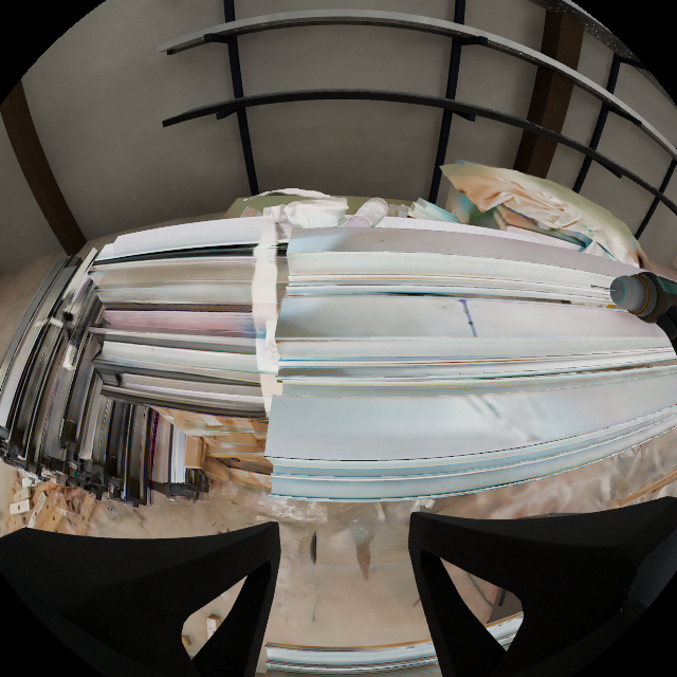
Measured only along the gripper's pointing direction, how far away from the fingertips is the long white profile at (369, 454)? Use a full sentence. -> Only counting the approach direction, the long white profile at (369, 454) is forward of the fingertip plane by 0.074 m.
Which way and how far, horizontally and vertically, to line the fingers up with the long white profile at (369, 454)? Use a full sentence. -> The alignment correction needed for the long white profile at (369, 454) in the gripper's own frame is 0.016 m to the right and 0.008 m up.
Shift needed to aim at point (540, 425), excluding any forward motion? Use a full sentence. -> The alignment correction needed for point (540, 425) in the gripper's own frame is 0.137 m to the right and 0.014 m up.
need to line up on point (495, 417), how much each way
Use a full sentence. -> Aligning the claw with point (495, 417) in the tool frame takes 0.101 m to the right and 0.023 m up.
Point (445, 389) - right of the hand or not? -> yes
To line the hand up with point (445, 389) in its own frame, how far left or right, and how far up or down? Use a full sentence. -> The sideways and vertical offset from the gripper's axis to point (445, 389) is 0.079 m to the right and 0.041 m up.
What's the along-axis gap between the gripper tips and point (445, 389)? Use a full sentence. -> The forward offset of point (445, 389) from the gripper's fingertips along the approach axis is 0.121 m.
